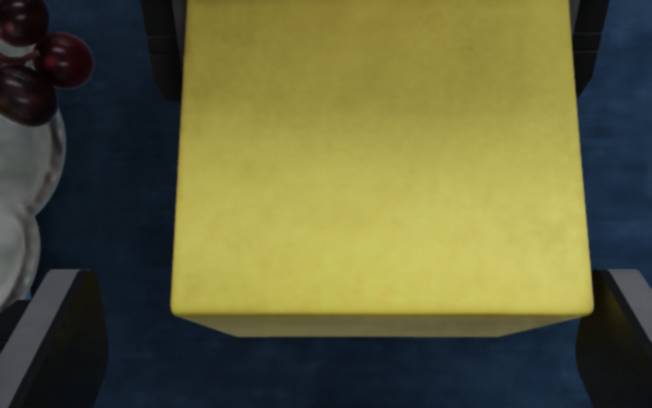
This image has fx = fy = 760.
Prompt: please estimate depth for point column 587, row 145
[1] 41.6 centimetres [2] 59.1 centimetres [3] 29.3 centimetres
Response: [3] 29.3 centimetres

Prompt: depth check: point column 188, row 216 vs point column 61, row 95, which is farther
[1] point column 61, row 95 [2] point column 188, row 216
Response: [1] point column 61, row 95

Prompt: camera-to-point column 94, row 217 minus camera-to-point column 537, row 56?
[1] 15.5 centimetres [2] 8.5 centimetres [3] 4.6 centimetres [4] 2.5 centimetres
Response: [1] 15.5 centimetres

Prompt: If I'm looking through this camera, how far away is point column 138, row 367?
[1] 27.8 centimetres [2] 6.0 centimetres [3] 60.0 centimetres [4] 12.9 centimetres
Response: [1] 27.8 centimetres

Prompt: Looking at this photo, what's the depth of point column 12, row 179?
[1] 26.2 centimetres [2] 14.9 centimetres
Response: [1] 26.2 centimetres

